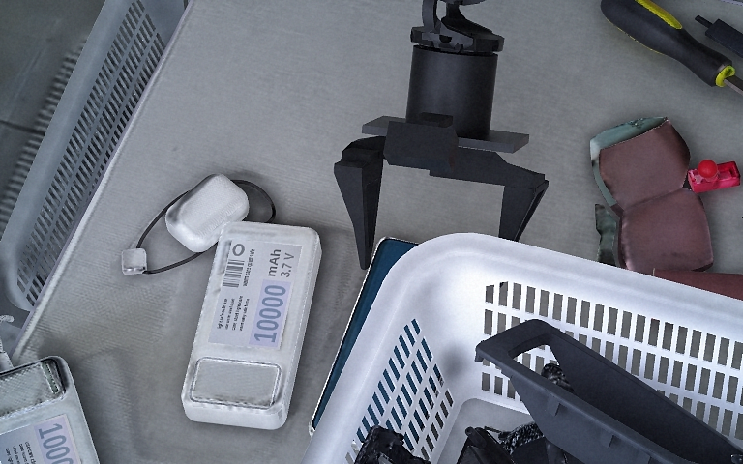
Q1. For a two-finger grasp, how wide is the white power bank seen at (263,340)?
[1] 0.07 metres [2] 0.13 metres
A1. 1

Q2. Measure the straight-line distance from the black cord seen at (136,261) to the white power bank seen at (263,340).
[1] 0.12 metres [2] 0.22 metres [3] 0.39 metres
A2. 1

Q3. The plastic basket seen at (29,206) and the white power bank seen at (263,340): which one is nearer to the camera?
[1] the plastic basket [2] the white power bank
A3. 2

